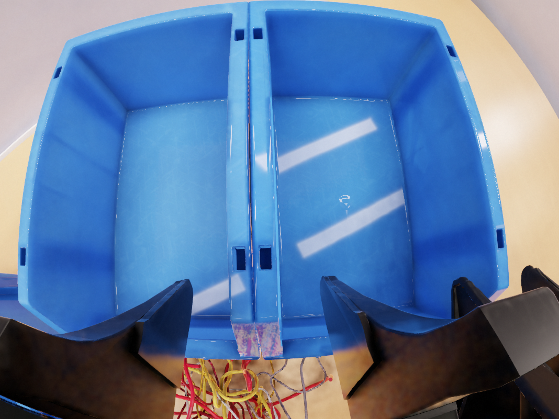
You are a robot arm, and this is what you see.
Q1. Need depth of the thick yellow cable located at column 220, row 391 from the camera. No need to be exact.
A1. Maybe 7 in.

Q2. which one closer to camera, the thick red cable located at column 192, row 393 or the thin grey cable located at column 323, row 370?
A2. The thick red cable, it seems.

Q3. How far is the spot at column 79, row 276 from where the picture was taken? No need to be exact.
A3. Somewhere near 7 in.

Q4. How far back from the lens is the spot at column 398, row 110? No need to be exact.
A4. Approximately 10 in.

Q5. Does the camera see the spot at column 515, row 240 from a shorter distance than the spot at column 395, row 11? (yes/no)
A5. No.

